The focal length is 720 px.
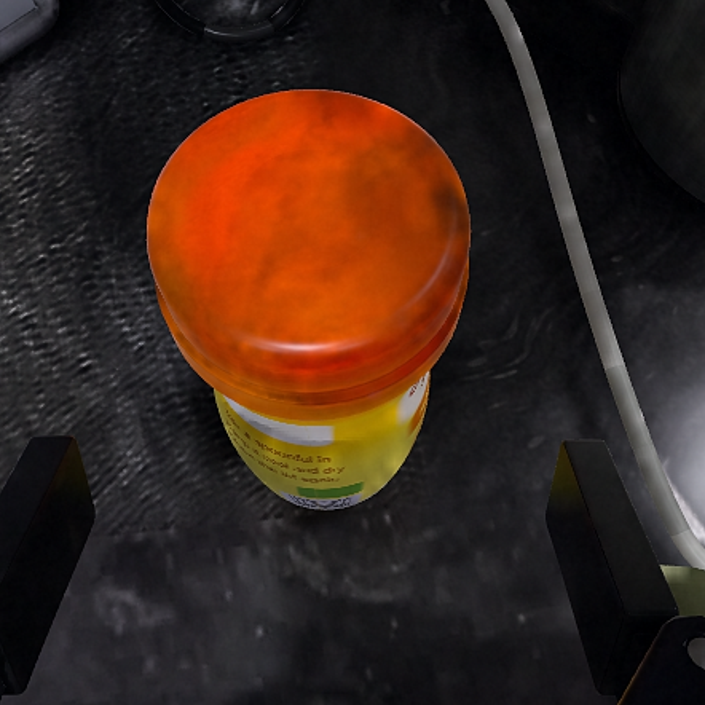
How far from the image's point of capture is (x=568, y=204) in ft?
1.056

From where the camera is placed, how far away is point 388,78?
38.7 cm

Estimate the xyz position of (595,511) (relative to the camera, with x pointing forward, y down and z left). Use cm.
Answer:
(11.3, 2.5, -3.8)

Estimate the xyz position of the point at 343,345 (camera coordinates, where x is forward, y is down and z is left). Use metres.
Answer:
(0.141, -0.001, 0.002)

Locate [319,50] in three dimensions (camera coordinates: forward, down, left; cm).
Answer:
(39.5, -16.7, 1.8)

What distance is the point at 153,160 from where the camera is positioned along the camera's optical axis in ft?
1.198

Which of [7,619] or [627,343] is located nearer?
[7,619]

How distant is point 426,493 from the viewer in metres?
0.302

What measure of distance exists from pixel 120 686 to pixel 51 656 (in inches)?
1.15

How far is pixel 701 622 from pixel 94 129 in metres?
0.363

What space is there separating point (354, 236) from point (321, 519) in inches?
6.89

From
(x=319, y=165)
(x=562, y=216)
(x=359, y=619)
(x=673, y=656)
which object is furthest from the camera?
(x=562, y=216)

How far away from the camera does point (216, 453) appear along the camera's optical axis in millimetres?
308

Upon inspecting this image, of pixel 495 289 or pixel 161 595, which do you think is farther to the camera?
pixel 495 289

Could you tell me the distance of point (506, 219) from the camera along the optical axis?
1.162 ft

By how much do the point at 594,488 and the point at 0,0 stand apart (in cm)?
39.4

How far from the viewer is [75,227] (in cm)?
34.9

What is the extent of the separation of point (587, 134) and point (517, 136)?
0.037 meters

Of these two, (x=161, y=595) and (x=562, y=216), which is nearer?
(x=161, y=595)

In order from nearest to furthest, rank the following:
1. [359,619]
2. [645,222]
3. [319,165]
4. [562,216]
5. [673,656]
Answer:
[673,656]
[319,165]
[359,619]
[562,216]
[645,222]

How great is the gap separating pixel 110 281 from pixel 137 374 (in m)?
0.050

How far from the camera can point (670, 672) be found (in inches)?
3.45

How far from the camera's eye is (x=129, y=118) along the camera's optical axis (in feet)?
1.230
